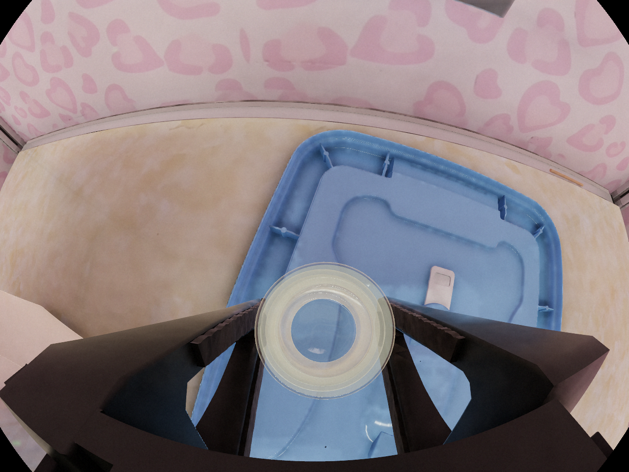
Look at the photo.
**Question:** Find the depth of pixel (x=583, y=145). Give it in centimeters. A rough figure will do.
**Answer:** 18 cm.

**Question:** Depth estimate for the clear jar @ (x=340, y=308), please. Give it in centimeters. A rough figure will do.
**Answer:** 13 cm.

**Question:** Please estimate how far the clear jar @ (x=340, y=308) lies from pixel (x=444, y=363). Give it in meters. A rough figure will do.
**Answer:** 0.08 m.

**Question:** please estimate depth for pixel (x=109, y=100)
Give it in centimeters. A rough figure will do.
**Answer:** 22 cm.

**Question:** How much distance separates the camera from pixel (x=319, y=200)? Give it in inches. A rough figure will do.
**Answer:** 7 in.

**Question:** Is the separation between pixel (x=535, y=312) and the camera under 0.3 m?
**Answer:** Yep.

